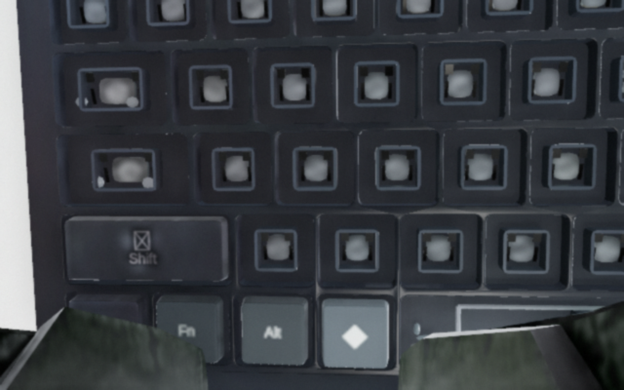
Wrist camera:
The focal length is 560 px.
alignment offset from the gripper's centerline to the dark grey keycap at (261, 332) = 9 millimeters left and 25 millimeters down
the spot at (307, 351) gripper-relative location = 1 millimeter right, 31 millimeters down and 32 millimeters forward
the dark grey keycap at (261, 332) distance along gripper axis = 32 millimeters
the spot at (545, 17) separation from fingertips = 90 millimeters
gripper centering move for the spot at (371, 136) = 17 millimeters right and 17 millimeters up
